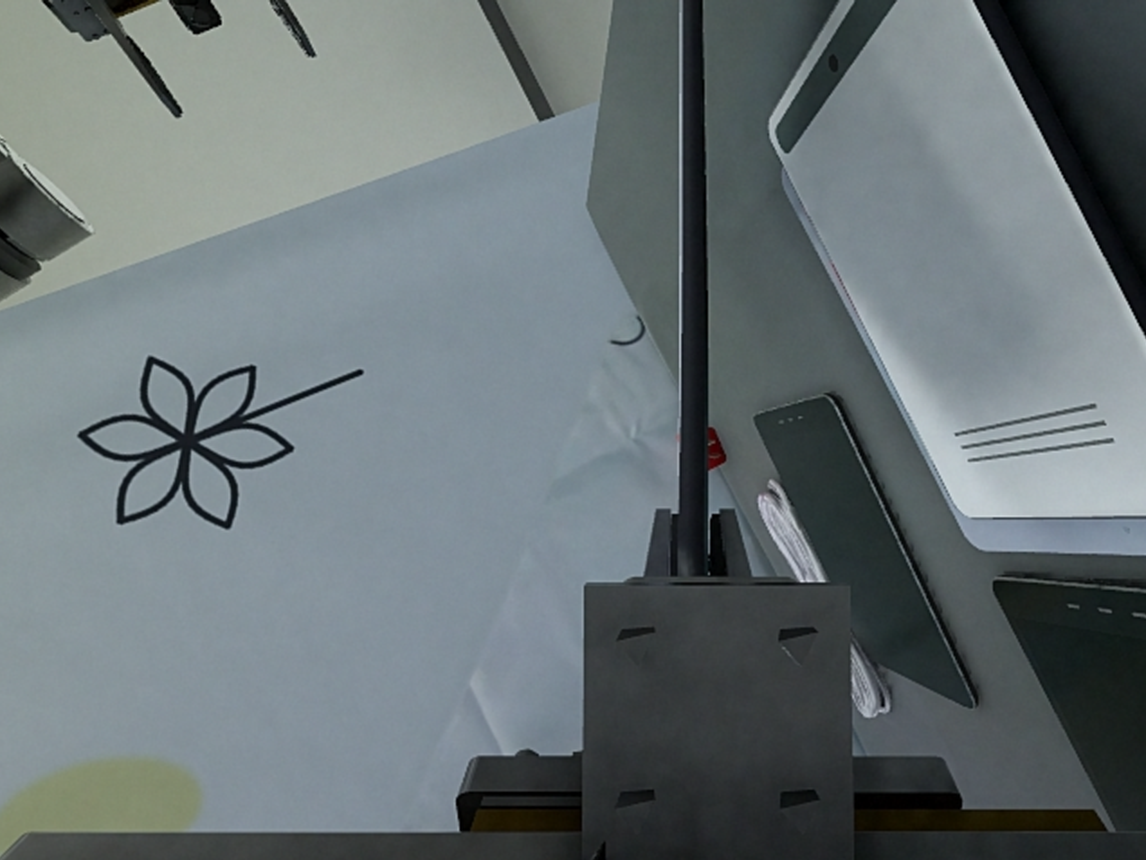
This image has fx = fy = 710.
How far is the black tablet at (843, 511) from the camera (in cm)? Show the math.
Actual span ~ 20.3 cm
Endpoints: (792, 402), (927, 688)
Span in the image = sqrt((927 - 792)**2 + (688 - 402)**2) = 316 px
Depth = focal length * actual span / span in the image = 710 * 20.3 / 316 = 45.6 cm
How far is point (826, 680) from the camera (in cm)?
7.2
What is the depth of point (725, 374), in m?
0.555
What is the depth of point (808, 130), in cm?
29.2
